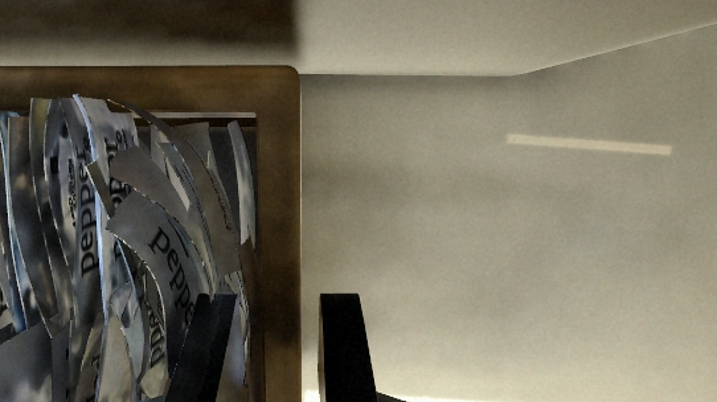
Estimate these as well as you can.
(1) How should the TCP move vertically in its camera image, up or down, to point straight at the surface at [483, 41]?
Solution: up
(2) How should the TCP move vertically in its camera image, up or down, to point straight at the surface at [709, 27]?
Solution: up
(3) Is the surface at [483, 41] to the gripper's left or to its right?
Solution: right
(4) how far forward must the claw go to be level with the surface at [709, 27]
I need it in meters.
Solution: 0.081
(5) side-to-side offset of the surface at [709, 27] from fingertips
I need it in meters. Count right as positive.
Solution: 0.125
